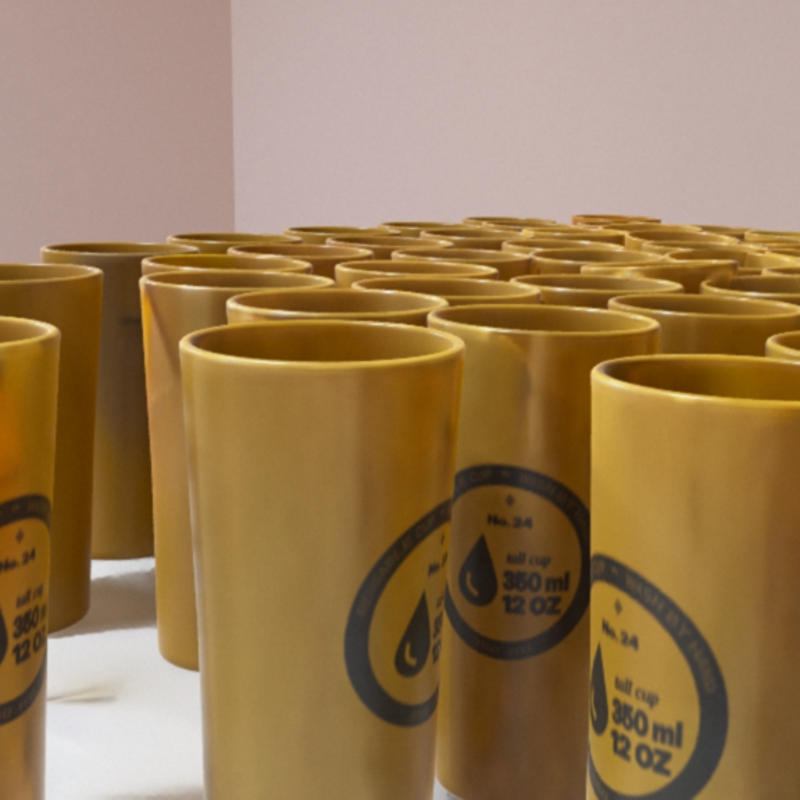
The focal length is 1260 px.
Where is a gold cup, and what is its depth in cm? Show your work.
Pixel: (350, 445)
Opposite edges: (193, 559), (446, 559)
Span in pixels = 446 − 193 = 253 px
Actual span ≈ 5.8 cm
Distance from the camera = focal length × actual span / span in pixels = 1260 × 5.8 / 253 = 28.9 cm
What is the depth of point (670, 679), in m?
0.246
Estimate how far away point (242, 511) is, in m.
0.274
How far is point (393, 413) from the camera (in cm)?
27.3
